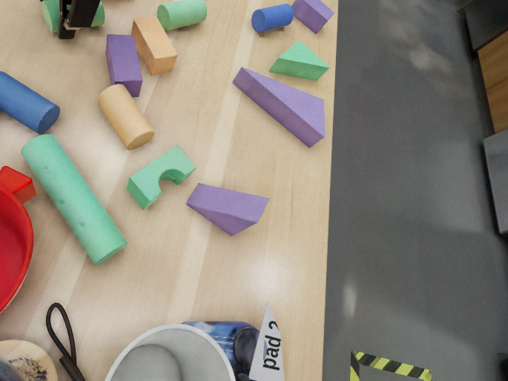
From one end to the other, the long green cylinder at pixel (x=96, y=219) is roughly 15.4cm.
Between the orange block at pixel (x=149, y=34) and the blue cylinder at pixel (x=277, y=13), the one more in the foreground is the orange block.
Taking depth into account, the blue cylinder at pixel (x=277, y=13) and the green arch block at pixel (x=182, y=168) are 37.2cm apart.
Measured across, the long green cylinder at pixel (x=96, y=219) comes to 3.9cm.
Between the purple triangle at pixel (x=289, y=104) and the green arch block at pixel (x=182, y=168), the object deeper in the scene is the purple triangle.
